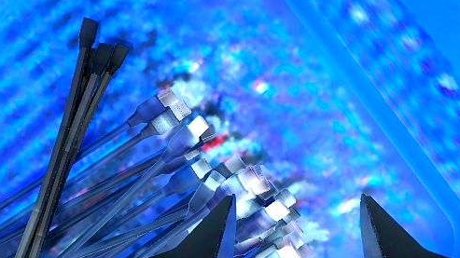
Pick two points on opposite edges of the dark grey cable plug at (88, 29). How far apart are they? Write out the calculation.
Real span ≈ 1.5 cm
Opposite edges: (84, 47), (91, 19)
Span in pixels = √((91 - 84)² + (47 - 19)²) = 29 px
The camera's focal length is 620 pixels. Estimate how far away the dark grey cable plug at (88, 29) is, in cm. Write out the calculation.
Distance = focal length · real span / span in pixels = 620 · 1.5 / 29 = 32.1 cm
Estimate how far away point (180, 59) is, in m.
0.32
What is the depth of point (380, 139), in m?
0.31
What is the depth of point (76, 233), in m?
0.32
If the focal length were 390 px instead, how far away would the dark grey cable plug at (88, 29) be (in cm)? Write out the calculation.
Distance = focal length · real span / span in pixels = 390 · 1.5 / 29 = 20.2 cm
